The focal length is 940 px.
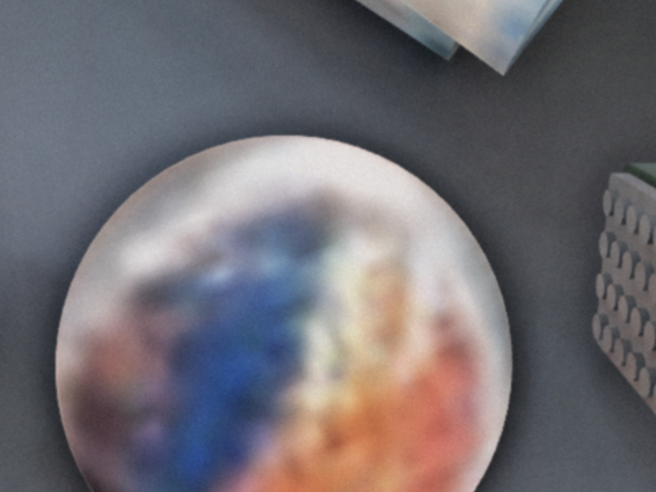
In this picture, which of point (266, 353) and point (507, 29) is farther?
point (266, 353)

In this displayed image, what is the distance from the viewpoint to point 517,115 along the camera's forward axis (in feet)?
0.458

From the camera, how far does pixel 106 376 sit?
122mm

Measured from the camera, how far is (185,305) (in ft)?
0.402

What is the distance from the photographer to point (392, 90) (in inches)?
5.50

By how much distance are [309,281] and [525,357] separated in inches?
1.31

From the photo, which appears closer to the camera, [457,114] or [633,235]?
[633,235]

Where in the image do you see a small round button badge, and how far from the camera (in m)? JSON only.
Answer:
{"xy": [297, 278], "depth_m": 0.124}

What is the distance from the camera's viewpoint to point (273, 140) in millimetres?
128

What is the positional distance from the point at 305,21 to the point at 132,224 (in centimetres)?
4.2

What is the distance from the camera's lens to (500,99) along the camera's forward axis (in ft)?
0.460

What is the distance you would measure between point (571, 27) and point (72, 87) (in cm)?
7.5

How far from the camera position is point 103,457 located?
12.1cm

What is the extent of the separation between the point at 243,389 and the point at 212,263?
0.017 meters

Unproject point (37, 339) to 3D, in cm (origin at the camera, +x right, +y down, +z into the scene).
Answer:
(-4.0, 1.3, 13.1)

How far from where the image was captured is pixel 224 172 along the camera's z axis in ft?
0.412

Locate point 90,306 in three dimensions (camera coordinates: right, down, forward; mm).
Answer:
(-31, 8, 123)
